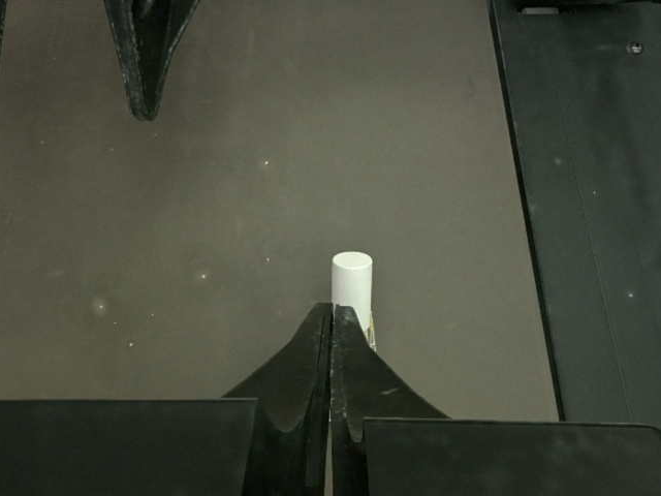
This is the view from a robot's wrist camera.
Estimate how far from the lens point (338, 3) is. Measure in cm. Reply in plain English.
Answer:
From the lens, point (338, 3) is about 31.4 cm away.
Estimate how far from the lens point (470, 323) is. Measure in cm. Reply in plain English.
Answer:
In this image, the depth of point (470, 323) is roughly 23.5 cm.
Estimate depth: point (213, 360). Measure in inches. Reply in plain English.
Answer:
Point (213, 360) has a depth from the camera of 9.1 in.
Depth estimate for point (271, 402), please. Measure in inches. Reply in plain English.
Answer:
Point (271, 402) sits 3.0 in from the camera.
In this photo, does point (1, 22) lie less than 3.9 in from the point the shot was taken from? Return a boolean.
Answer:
False
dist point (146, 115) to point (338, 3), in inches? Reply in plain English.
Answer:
In the real scene, point (146, 115) and point (338, 3) are separated by 7.2 in, point to point.
